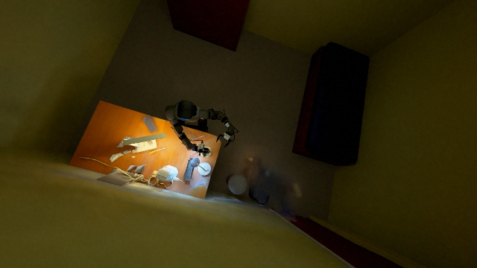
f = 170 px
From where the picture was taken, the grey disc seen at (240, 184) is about seven feet away.
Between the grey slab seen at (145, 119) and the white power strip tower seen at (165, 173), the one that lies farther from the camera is the grey slab.
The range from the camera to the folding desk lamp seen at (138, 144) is five feet.
